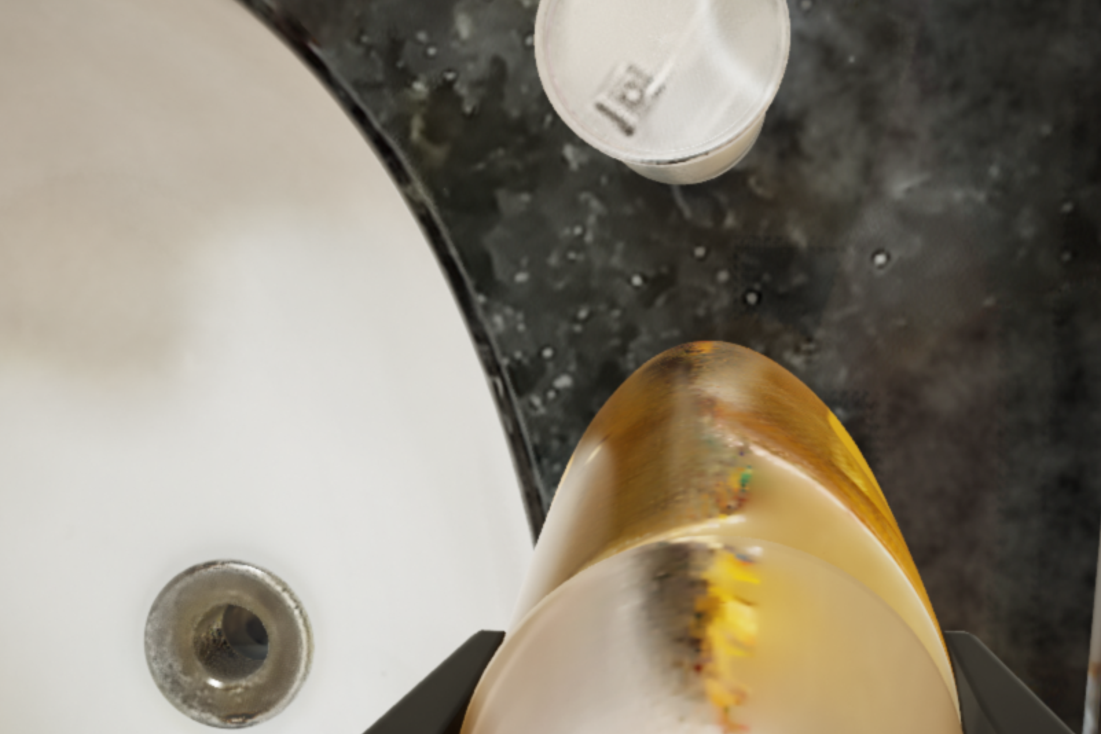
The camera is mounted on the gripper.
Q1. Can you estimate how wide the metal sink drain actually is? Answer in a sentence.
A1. The real width of the metal sink drain is roughly 5.9 centimeters.

